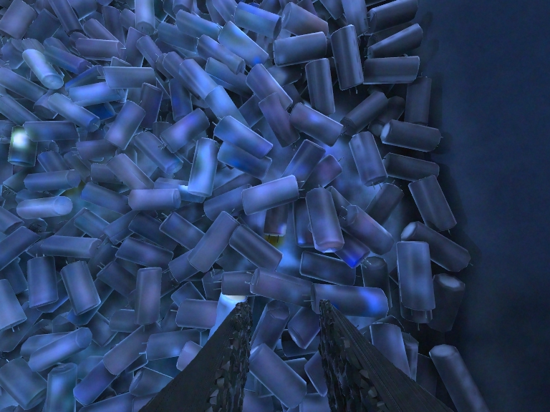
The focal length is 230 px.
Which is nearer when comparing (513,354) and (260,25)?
(513,354)

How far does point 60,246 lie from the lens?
13.7 centimetres

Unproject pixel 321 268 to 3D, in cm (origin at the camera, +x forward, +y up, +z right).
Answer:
(11.4, -3.1, 2.3)

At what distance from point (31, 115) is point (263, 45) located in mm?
174

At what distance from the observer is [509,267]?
99 mm

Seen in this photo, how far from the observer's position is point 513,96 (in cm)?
9.6

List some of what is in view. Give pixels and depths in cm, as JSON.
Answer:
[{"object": "capacitor", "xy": [45, 204], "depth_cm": 14.1}]

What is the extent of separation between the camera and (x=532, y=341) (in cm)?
9.0

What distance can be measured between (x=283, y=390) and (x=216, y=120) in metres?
0.145

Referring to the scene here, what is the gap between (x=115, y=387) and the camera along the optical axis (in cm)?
14.1

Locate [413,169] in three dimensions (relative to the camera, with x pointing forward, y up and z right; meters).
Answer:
(0.123, 0.019, 0.074)

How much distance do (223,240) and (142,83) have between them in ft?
0.411

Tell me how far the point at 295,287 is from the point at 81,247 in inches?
5.07

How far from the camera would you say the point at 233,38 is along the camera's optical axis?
0.128 meters

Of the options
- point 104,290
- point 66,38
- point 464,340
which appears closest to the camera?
point 464,340

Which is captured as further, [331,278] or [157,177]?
[157,177]

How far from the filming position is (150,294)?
120 millimetres

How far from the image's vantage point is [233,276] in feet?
0.366
